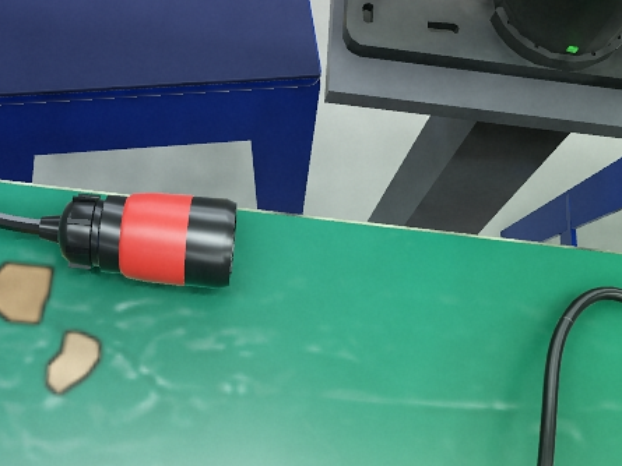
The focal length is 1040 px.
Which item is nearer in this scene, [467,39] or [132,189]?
[467,39]

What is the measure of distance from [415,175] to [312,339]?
0.842 feet

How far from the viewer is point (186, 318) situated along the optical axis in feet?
1.41

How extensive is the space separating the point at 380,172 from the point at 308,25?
493 mm

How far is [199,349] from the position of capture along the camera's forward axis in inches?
16.74

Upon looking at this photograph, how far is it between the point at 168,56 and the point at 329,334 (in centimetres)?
41.2

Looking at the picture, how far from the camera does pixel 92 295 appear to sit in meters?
0.43

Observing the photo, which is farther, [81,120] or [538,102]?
[81,120]

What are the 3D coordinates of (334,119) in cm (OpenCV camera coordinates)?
(3.0, -14.4, 130.8)

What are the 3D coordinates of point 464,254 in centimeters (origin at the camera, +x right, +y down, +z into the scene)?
(6.8, 1.0, 45.8)

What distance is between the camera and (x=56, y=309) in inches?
16.59

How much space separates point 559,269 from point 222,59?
1.332ft

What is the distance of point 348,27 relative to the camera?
473mm

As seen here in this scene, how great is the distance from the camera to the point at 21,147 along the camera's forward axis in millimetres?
838

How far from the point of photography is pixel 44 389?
16.13 inches

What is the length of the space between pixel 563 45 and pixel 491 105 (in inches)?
1.64

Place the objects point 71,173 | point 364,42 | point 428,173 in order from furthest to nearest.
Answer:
point 71,173
point 428,173
point 364,42

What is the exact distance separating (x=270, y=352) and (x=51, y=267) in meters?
0.10

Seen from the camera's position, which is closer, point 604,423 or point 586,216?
point 604,423

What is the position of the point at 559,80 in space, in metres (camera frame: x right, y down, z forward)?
(0.117, -0.072, 0.490)

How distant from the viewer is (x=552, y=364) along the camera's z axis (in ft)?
1.37

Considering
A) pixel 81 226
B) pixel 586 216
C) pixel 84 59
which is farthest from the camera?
pixel 586 216

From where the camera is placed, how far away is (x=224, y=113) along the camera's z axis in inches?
33.11
